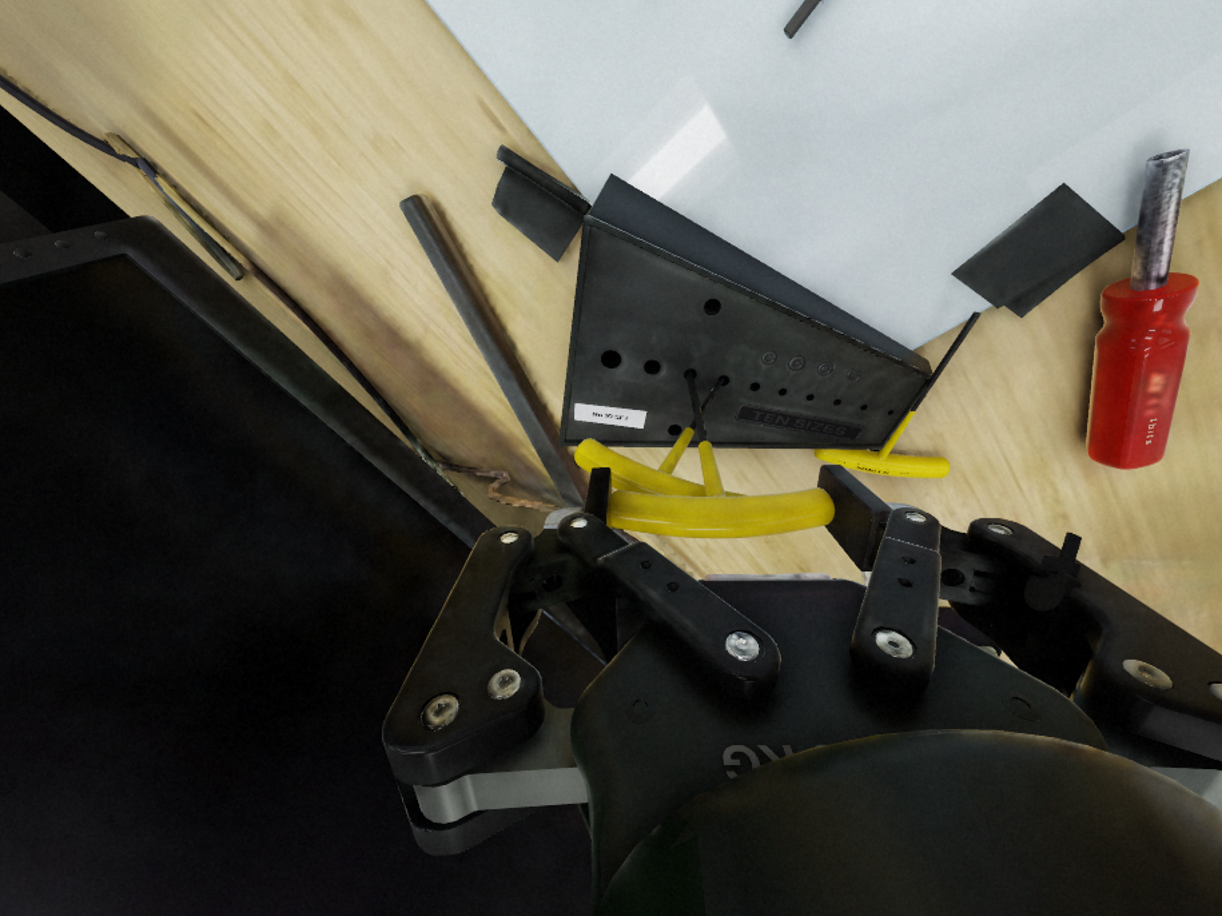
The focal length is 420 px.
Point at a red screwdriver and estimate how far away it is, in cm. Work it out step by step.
Pixel: (1129, 437)
Endpoints: (1119, 468), (1173, 151)
Span in the image = sqrt((1173 - 1119)^2 + (468 - 151)^2) = 322 px
Actual span: about 14.9 cm
Depth = focal length * actual span / span in the image = 420 * 14.9 / 322 = 19.4 cm
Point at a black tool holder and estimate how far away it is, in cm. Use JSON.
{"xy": [819, 354], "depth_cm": 22.0}
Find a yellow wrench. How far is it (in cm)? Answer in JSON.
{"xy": [813, 504], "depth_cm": 14.5}
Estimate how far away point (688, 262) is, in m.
0.19
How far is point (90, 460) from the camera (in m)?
0.17
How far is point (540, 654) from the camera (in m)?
0.28
